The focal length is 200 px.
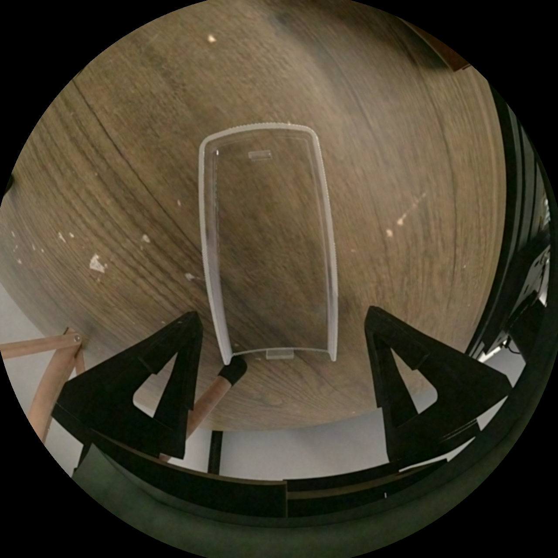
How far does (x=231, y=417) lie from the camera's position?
317 millimetres

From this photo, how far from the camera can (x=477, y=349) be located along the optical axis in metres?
0.20

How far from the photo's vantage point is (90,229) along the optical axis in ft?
0.26

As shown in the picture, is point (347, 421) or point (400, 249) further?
point (347, 421)

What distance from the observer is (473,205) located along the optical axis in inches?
2.84

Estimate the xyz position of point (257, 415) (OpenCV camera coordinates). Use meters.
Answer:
(-0.039, 0.245, 0.296)

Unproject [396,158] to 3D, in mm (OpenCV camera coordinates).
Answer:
(51, -53, 65)

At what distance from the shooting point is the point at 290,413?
0.28 metres

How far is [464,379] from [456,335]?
20.5 centimetres

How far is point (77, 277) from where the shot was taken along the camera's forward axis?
0.10m

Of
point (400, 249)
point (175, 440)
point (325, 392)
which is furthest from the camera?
point (325, 392)

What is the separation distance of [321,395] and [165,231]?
249 mm

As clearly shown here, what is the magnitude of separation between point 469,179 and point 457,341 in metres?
0.21

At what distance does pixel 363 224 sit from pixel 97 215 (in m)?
0.14

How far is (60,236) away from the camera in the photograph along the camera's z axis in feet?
0.26

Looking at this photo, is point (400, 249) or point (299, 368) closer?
point (400, 249)

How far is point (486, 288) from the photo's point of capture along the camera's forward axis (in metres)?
0.12
